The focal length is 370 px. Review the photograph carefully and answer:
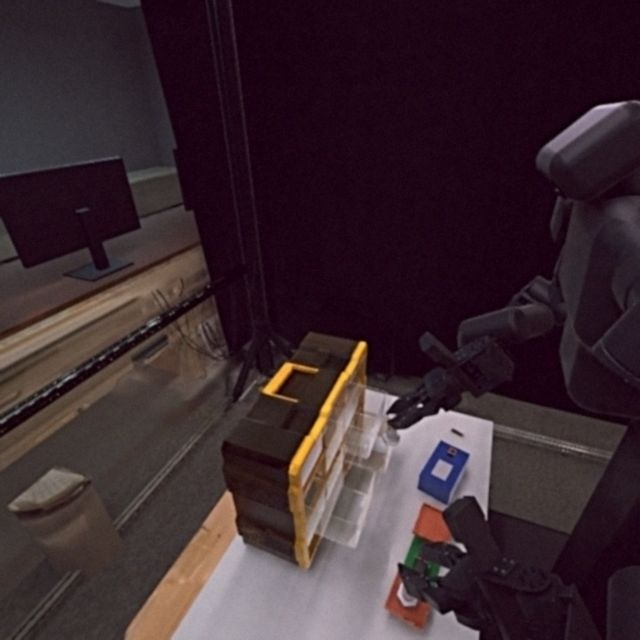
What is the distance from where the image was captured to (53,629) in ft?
3.946

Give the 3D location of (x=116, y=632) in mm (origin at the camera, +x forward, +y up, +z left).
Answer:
(1191, -993, 647)

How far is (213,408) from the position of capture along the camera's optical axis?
2057 millimetres

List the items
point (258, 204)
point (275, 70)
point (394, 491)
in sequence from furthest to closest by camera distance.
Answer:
point (258, 204), point (275, 70), point (394, 491)

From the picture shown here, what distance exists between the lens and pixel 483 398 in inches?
81.07

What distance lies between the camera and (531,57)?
134.5 cm

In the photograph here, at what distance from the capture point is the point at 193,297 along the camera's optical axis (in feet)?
5.315

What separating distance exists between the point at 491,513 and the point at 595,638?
938 millimetres

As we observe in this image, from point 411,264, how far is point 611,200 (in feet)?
4.531

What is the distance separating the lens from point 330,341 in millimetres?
910

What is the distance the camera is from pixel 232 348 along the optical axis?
2.444 metres

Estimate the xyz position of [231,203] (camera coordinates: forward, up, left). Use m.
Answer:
(2.150, 0.668, 0.508)

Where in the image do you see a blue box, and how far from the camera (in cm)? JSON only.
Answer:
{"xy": [446, 474], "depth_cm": 88.3}

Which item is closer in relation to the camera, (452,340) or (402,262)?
(402,262)

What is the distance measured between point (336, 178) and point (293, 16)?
0.672 m

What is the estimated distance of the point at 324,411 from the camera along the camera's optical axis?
0.704m

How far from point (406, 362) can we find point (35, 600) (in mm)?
1863

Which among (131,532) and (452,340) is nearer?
(131,532)
